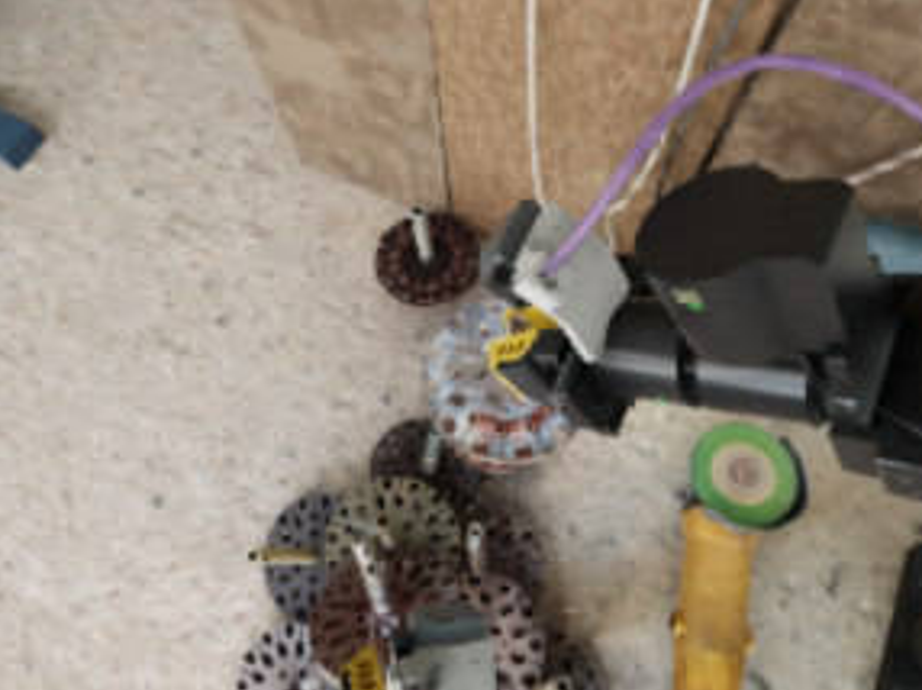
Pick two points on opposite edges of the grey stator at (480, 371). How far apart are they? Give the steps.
True span ~ 13.8 cm
Opposite edges: (454, 312), (521, 464)
Apparent span = sqrt((521 - 454)**2 + (464 - 312)**2) = 166 px
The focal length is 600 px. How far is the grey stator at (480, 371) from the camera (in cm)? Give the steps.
Depth = focal length * true span / apparent span = 600 * 13.8 / 166 = 49.9 cm
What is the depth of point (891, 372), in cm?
23.4
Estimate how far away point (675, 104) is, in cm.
24.1
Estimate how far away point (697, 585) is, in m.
0.595
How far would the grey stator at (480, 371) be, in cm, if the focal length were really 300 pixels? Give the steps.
Depth = focal length * true span / apparent span = 300 * 13.8 / 166 = 24.9 cm
